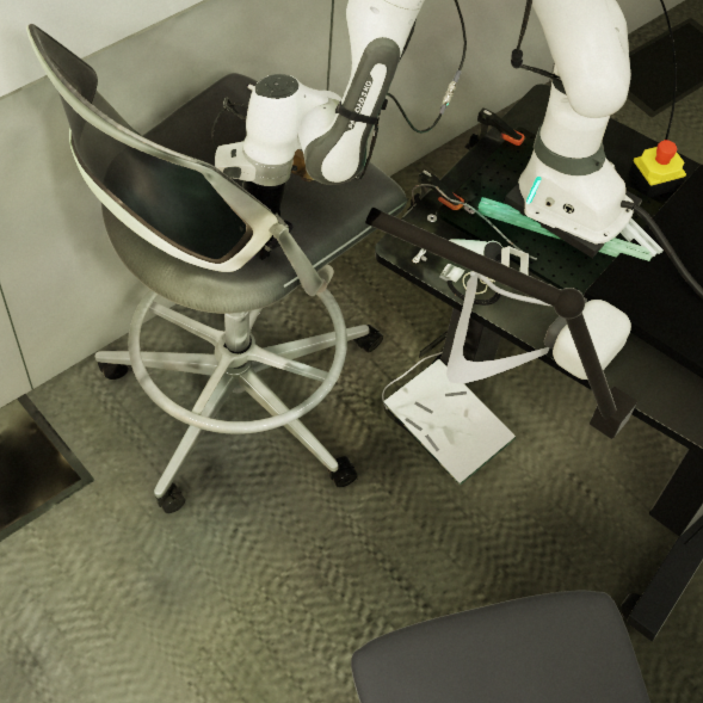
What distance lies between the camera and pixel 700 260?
217.7cm

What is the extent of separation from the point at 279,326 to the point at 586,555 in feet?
3.15

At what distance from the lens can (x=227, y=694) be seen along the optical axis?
2444mm

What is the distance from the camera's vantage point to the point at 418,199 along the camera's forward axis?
2.31 metres

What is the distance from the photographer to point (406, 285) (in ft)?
10.13

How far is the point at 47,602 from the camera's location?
253.3cm

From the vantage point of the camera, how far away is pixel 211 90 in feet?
7.77

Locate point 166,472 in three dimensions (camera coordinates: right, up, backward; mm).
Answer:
(-420, -274, -2616)

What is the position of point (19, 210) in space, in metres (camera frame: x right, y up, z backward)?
(-0.681, 0.289, -2.368)

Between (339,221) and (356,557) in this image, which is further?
(356,557)

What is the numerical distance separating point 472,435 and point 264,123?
1.07m

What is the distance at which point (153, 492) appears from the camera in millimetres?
2699

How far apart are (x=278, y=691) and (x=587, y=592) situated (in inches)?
29.18

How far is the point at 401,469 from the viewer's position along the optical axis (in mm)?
2774

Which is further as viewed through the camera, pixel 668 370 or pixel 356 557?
pixel 356 557

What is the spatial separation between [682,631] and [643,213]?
3.352 ft

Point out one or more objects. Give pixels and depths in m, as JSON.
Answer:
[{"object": "office chair", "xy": [147, 204], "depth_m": 1.950}, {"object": "stop button", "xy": [647, 177], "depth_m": 2.272}]

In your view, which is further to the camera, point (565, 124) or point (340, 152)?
point (565, 124)
